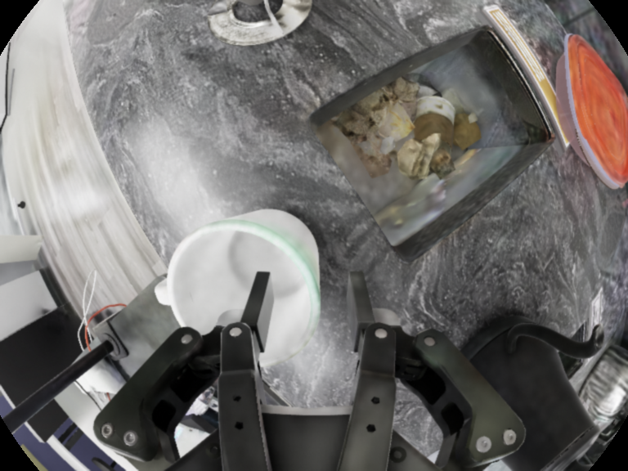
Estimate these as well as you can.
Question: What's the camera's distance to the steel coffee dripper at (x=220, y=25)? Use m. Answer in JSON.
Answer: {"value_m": 0.162}

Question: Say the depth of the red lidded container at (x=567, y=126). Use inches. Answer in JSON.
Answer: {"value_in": 5.9}

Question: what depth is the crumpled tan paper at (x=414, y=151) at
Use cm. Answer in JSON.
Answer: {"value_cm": 34.8}

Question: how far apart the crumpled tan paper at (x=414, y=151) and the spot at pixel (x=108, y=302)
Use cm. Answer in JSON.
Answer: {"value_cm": 181.6}

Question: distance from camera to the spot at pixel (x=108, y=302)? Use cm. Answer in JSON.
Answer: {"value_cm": 120.1}

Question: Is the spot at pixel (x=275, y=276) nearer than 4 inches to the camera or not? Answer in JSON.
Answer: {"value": false}

